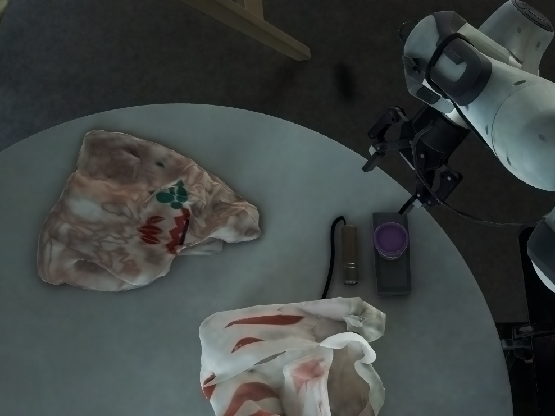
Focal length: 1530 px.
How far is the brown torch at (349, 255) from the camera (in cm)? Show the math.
Actual span ≈ 9.0 cm
Edge pixels: (349, 225), (350, 285)
Span in pixels = √((350 − 349)² + (285 − 225)²) = 60 px
Distance = focal length × actual span / span in pixels = 1530 × 9.0 / 60 = 229.5 cm
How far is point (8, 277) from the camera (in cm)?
229.0
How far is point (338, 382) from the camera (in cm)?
221.2
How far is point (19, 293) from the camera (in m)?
2.280
